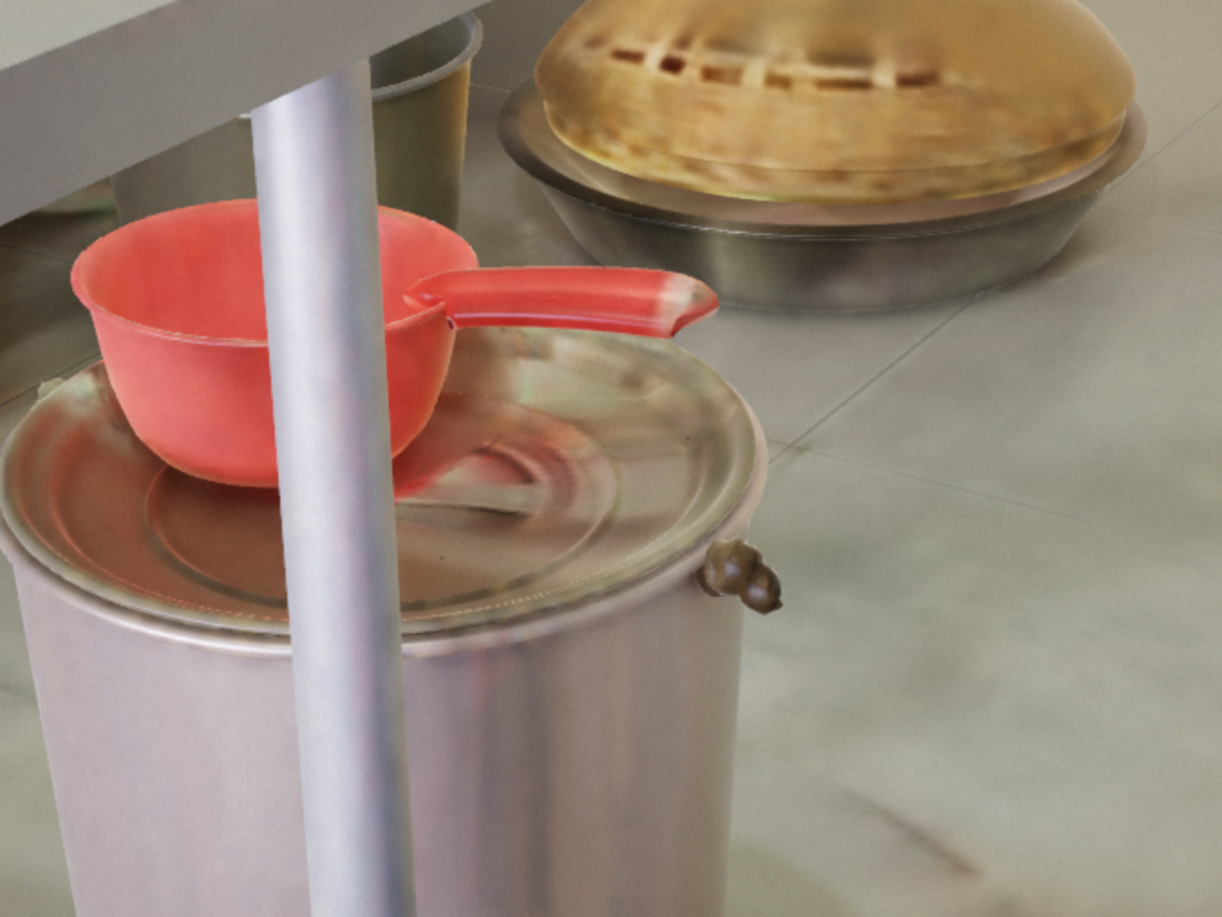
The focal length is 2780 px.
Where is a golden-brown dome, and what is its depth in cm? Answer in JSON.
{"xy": [807, 98], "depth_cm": 240.9}
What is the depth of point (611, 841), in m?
1.160
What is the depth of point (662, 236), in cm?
243.8
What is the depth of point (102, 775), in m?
1.152
